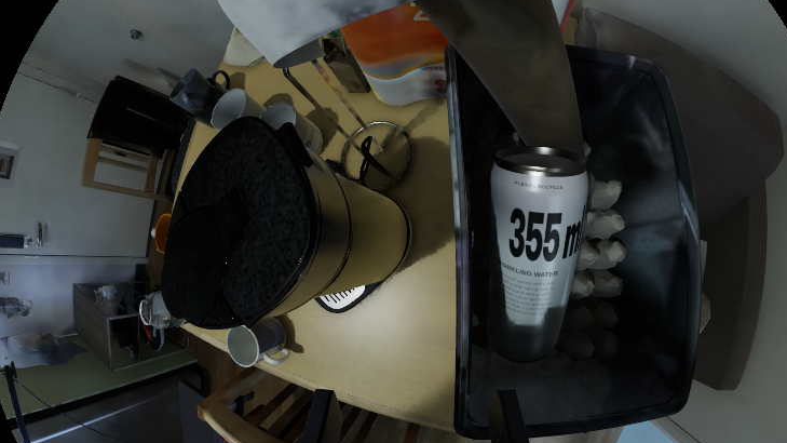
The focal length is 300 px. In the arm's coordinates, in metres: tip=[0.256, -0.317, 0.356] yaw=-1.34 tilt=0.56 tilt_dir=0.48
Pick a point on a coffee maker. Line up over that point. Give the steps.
Coffee maker: at (258, 237)
Where the gripper would land: (449, 294)
Error right in the picture ≈ -0.124 m
Error up in the picture ≈ 0.069 m
Picture right, in the arm's axes = (cos(yaw), sin(yaw)) = (cos(-1.34), sin(-1.34)) = (0.229, -0.973)
Picture up, in the arm's axes = (-sin(yaw), cos(yaw)) = (0.973, 0.229)
Move = error right * picture right + error up * picture up = -0.124 * (0.229, -0.973) + 0.069 * (0.973, 0.229) = (0.039, 0.136) m
Goal = tip + move = (0.256, -0.317) + (0.039, 0.136) = (0.295, -0.181) m
Length of the move = sqrt(0.039^2 + 0.136^2) = 0.141 m
Lined up before moving (within 0.02 m)? 0.141 >= 0.02, so no
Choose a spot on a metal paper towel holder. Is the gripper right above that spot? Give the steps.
Metal paper towel holder: at (326, 116)
Where the gripper would land: (449, 294)
Error right in the picture ≈ -0.133 m
Error up in the picture ≈ 0.222 m
Picture right, in the arm's axes = (cos(yaw), sin(yaw)) = (cos(-1.34), sin(-1.34)) = (0.229, -0.973)
Picture up, in the arm's axes = (-sin(yaw), cos(yaw)) = (0.973, 0.229)
Move = error right * picture right + error up * picture up = -0.133 * (0.229, -0.973) + 0.222 * (0.973, 0.229) = (0.186, 0.180) m
Goal = tip + move = (0.256, -0.317) + (0.186, 0.180) = (0.442, -0.137) m
Length of the move = sqrt(0.186^2 + 0.180^2) = 0.259 m
Lined up (within 0.02 m)? 0.259 >= 0.02, so no
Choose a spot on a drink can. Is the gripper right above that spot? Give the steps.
Drink can: at (548, 227)
Where the gripper would land: (449, 294)
Error right in the picture ≈ 0.063 m
Error up in the picture ≈ 0.070 m
Picture right, in the arm's axes = (cos(yaw), sin(yaw)) = (cos(-1.34), sin(-1.34)) = (0.229, -0.973)
Picture up, in the arm's axes = (-sin(yaw), cos(yaw)) = (0.973, 0.229)
Move = error right * picture right + error up * picture up = 0.063 * (0.229, -0.973) + 0.070 * (0.973, 0.229) = (0.083, -0.045) m
Goal = tip + move = (0.256, -0.317) + (0.083, -0.045) = (0.339, -0.362) m
Length of the move = sqrt(0.083^2 + (-0.045)^2) = 0.094 m
Lined up (within 0.02 m)? 0.094 >= 0.02, so no
